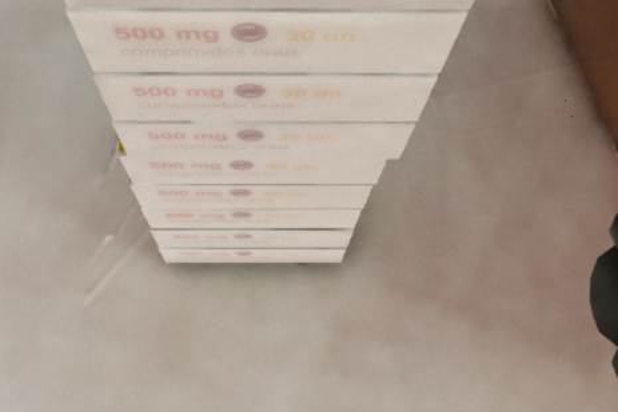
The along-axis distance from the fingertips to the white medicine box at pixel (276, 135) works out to 7.7 cm.
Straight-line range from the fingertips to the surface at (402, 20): 5.8 cm.
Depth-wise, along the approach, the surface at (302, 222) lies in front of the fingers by 11.4 cm.
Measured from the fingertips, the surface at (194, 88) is 7.1 cm away.
